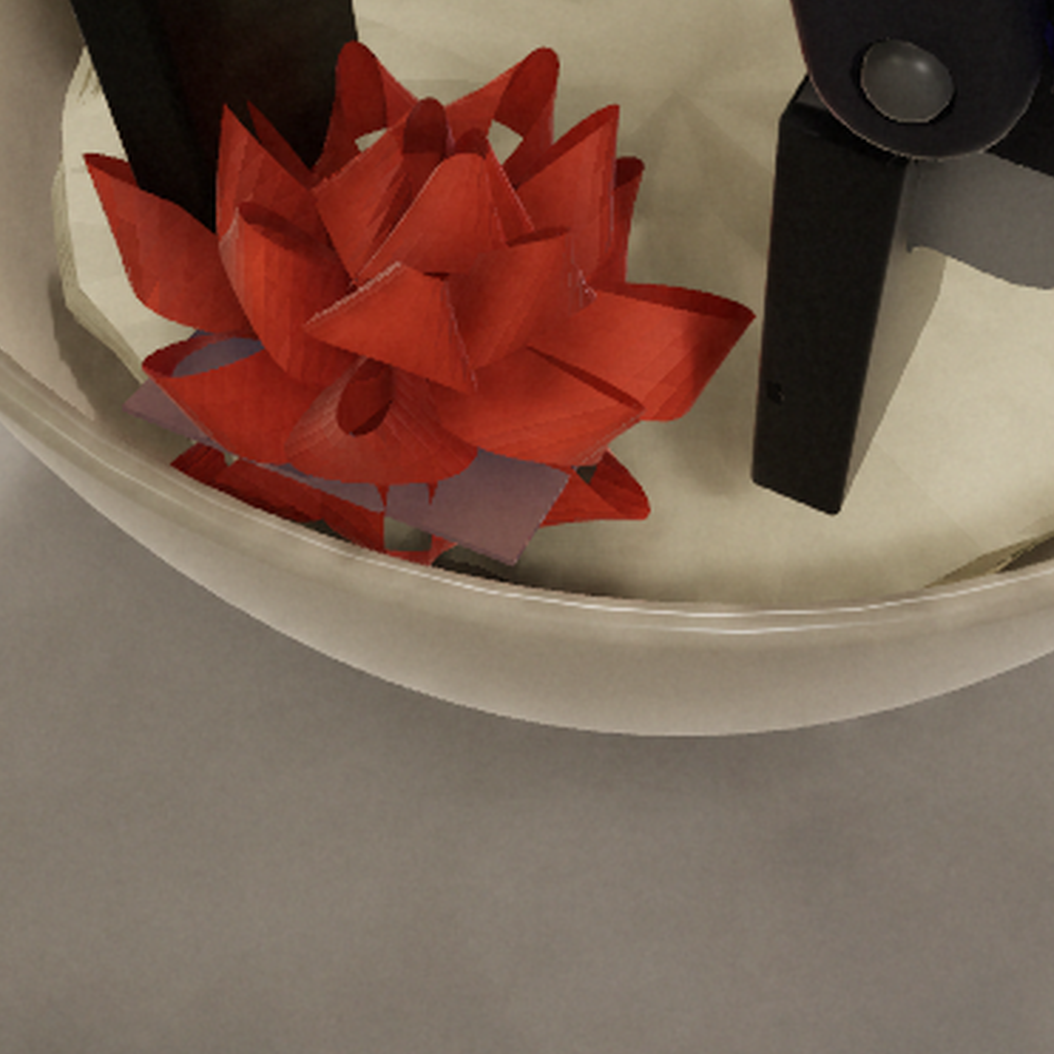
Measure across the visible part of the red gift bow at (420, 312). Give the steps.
True size ≈ 4.1 cm
Opposite edges: (156, 424), (630, 224)
Size in the image = √((630 − 156)² + (424 − 224)²) = 514 px
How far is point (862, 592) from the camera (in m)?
0.150
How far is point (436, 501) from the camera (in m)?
0.128
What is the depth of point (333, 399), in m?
0.117
